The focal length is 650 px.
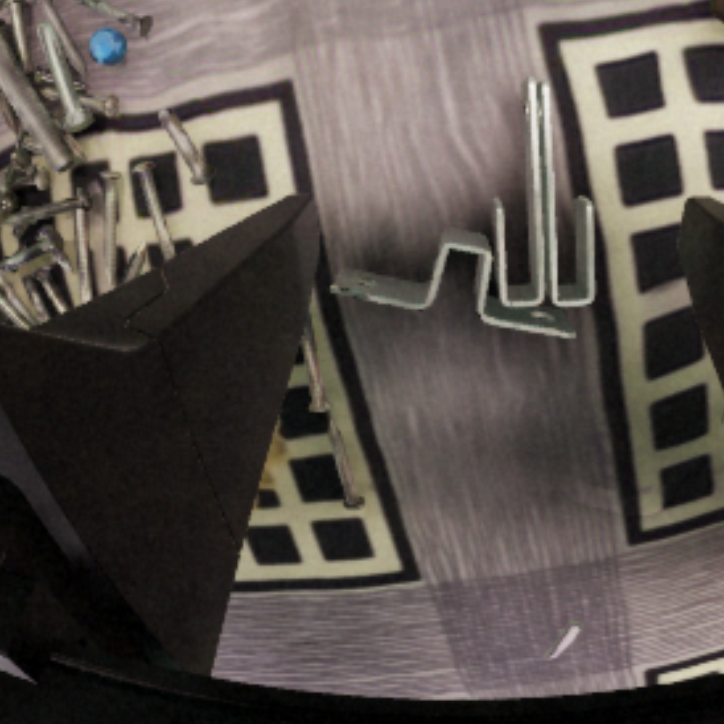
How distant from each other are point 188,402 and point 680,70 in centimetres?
11.8

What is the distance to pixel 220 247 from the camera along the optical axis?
8.2cm

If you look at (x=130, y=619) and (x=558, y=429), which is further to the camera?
(x=558, y=429)

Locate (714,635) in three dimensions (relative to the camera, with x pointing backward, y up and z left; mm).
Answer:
(-170, -92, -100)

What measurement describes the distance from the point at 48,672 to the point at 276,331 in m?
0.056

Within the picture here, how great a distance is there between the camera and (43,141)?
0.130 m

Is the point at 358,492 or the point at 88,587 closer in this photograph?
the point at 88,587

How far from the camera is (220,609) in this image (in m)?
0.081

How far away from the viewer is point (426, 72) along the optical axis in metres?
0.124

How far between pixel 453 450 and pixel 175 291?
98 mm

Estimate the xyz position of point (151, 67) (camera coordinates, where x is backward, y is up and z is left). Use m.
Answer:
(-0.133, 0.063, 0.051)

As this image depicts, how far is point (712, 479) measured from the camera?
15.0 cm

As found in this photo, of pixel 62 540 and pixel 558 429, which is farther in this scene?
pixel 558 429

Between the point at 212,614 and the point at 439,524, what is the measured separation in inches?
3.69

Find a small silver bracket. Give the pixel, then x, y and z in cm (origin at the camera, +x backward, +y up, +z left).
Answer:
(550, 326), at (-12.3, 0.6, -3.7)

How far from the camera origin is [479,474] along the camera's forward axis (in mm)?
156

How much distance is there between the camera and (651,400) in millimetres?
143

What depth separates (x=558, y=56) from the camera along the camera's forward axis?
0.119 m
